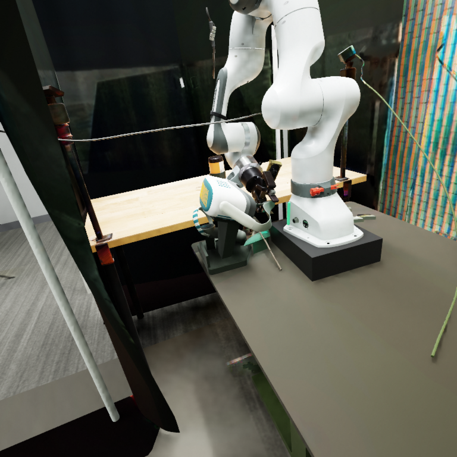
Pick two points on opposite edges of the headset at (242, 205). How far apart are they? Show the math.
Actual size: about 20.7 cm
Edge pixels: (200, 191), (269, 214)
Apparent size = sqrt((269 - 200)^2 + (214 - 191)^2) = 73 px
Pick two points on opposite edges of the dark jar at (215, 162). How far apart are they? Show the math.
Actual size: about 8.2 cm
Edge pixels: (215, 155), (217, 173)
Apparent size = sqrt((217 - 215)^2 + (173 - 155)^2) = 18 px
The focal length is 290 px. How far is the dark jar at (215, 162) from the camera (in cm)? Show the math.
Depth = focal length * actual size / apparent size = 290 * 8.2 / 18 = 132.1 cm
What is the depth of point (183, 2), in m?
1.510
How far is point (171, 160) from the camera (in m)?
1.774
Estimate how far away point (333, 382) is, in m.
0.475
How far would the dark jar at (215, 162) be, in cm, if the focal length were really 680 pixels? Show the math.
Depth = focal length * actual size / apparent size = 680 * 8.2 / 18 = 309.8 cm
